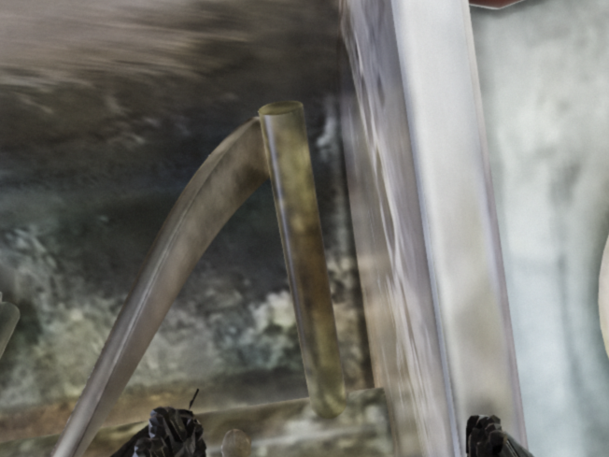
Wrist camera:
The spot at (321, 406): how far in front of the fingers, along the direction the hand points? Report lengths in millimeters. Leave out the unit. 210
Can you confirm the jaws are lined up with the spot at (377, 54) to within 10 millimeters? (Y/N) N
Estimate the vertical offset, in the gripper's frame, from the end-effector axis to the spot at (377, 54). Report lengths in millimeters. up 20
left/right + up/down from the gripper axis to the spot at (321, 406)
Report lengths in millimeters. left 8; down 177
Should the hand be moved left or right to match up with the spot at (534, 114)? right
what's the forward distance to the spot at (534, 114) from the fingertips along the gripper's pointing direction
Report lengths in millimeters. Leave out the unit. 110
